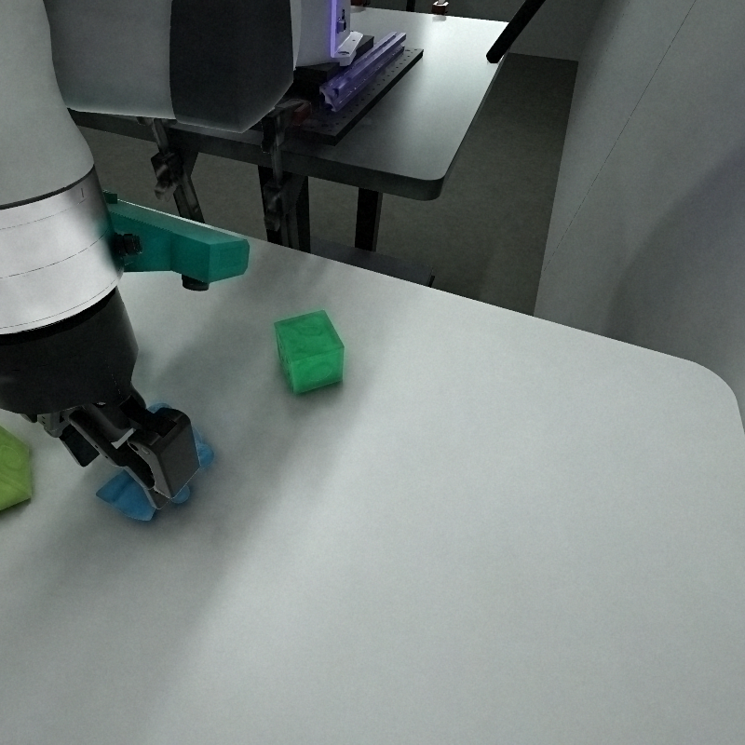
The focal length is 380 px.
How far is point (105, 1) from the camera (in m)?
0.143
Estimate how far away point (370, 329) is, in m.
0.443
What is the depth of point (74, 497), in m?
0.322
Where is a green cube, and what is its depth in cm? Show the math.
Position in the image: (314, 366)
Opposite edges: (300, 315), (322, 386)
Span in pixels = sqrt((322 - 300)^2 + (386 - 315)^2) = 74 px
Actual span: about 7.4 cm
Distance = focal length * actual span / span in pixels = 380 * 7.4 / 74 = 38.0 cm
